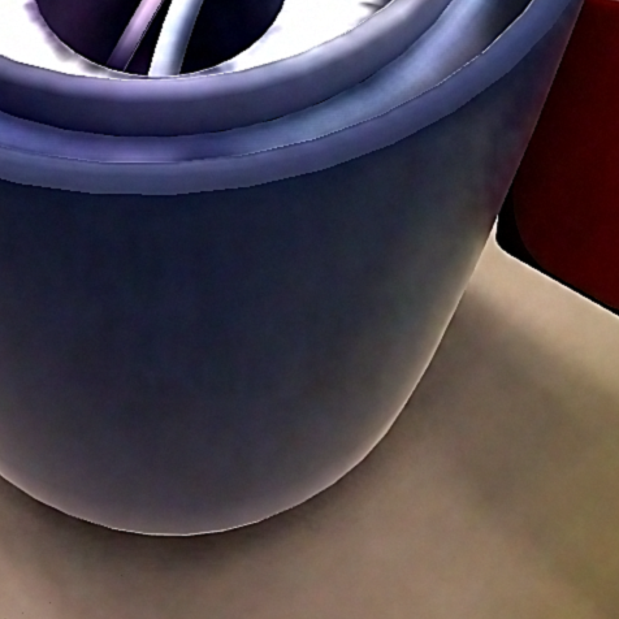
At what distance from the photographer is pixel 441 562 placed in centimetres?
20.3

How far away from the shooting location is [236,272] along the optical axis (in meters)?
0.102

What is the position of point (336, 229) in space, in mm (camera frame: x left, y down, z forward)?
(-2, -7, 101)

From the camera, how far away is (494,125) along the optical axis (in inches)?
4.09

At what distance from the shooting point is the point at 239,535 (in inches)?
7.91

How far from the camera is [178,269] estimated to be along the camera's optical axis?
3.93 inches

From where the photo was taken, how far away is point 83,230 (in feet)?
0.308

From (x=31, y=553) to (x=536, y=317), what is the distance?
0.341ft

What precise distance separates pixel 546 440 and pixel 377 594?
0.141 feet

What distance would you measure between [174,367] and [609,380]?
0.125 meters

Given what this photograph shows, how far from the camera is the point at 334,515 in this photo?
204 mm

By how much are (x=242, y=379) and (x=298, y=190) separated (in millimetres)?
35

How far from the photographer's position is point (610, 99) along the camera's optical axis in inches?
5.29

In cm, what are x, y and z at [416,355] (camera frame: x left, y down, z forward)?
(-1.4, 0.6, 15.1)

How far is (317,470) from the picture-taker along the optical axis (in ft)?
0.548

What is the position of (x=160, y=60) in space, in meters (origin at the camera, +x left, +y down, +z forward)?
(0.018, -0.029, 0.135)

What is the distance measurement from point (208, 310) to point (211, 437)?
34mm
